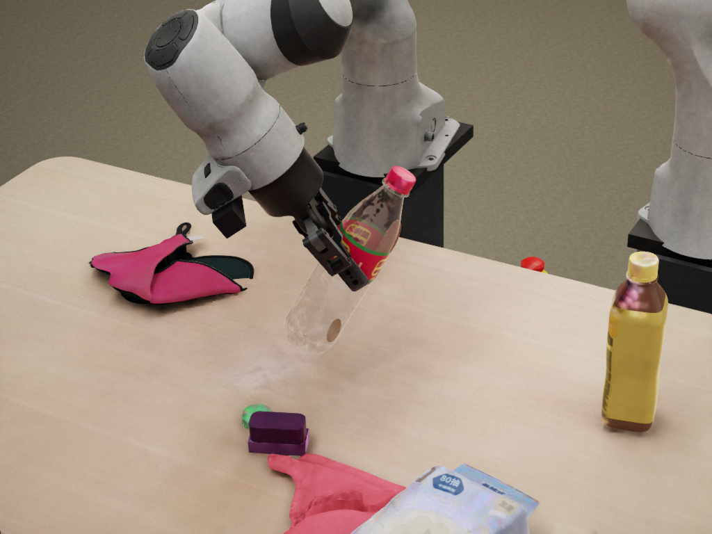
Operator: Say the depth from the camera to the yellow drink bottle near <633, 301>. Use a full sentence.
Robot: The camera is 136 cm from the yellow drink bottle near <633, 301>.
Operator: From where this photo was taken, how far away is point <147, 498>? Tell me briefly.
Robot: Somewhere near 139 cm.
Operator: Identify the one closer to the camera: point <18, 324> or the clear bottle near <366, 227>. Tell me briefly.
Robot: The clear bottle near <366, 227> is the nearer one.
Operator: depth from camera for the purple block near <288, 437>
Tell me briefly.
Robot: Somewhere near 142 cm.
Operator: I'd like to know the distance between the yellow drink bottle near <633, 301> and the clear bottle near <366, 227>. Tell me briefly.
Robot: That's roughly 29 cm.
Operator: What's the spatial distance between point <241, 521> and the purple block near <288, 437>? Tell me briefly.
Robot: They're about 11 cm apart.
